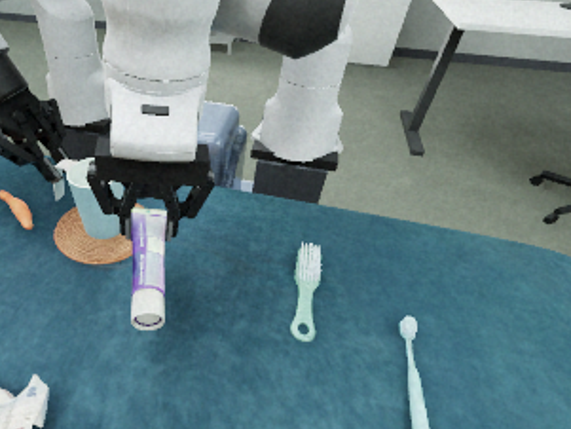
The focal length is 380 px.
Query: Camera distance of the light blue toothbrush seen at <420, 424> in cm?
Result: 41.8
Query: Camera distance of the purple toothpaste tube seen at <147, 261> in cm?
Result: 38.4
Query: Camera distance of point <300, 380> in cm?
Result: 43.4
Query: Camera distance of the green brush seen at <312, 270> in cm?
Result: 56.2
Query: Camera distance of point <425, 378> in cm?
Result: 47.6
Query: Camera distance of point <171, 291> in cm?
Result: 48.5
